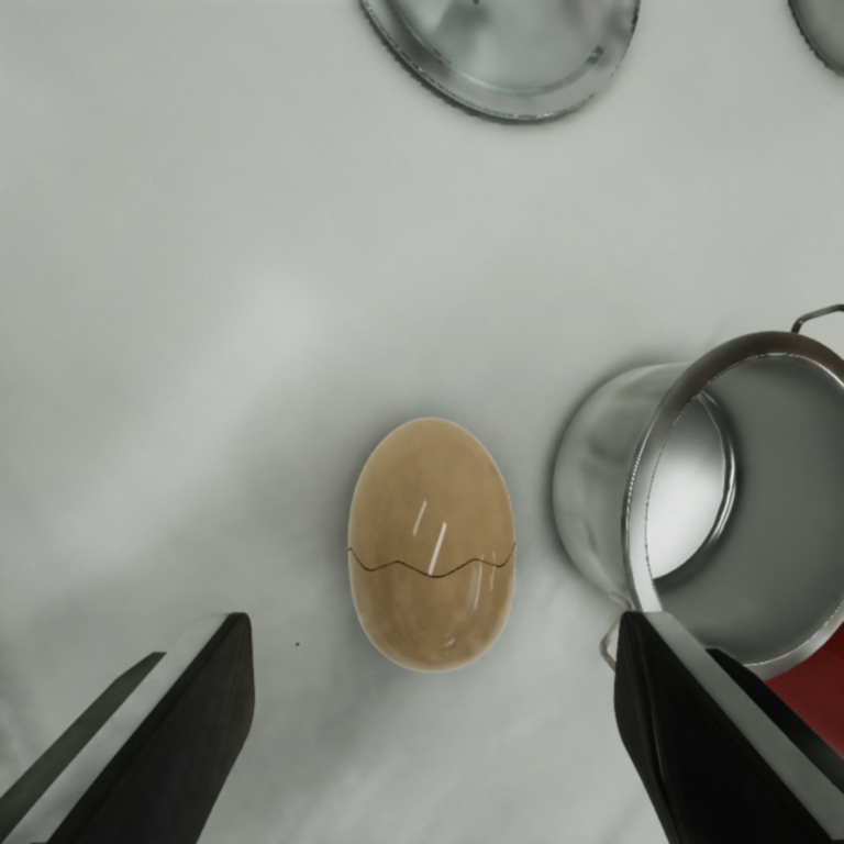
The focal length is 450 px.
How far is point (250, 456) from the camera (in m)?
0.126
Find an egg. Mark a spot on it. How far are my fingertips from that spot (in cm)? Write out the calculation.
Where the fingertips would meet: at (431, 637), depth ≈ 7.9 cm
Egg: at (452, 477), depth ≈ 10.3 cm
Ahead = object depth − fingertip depth = 10.3 − 7.9 = 2.4 cm
Right of the fingertips ≈ 0.5 cm
Down from the fingertips ≈ -2.5 cm
Total distance = √(ahead² + right² + down²) = √(2.4² + 0.5² + (-2.5)²) = 3.5 cm
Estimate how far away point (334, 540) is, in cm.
13.5
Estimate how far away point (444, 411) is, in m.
0.143
